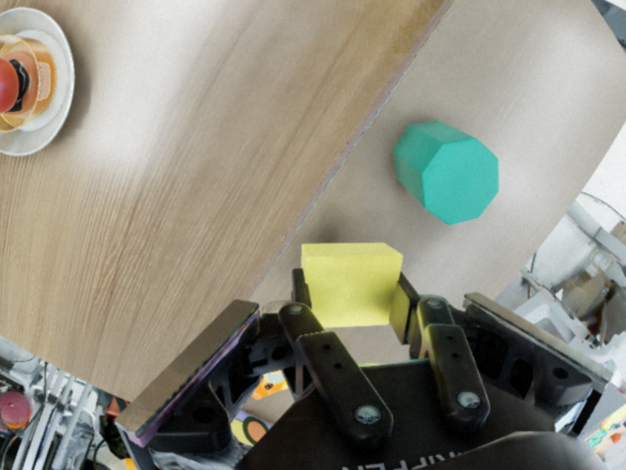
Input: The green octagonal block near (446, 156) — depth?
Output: Looks like 13.6 centimeters.
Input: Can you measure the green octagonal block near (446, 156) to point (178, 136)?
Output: Best guess: 23.0 centimeters.
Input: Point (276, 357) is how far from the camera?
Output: The camera is 12.2 centimeters from point (276, 357).
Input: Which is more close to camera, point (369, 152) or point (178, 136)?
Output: Point (369, 152) is closer to the camera.
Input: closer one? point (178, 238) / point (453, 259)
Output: It looks like point (453, 259) is nearer.
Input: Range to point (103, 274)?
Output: Roughly 33.9 centimeters from the viewpoint.
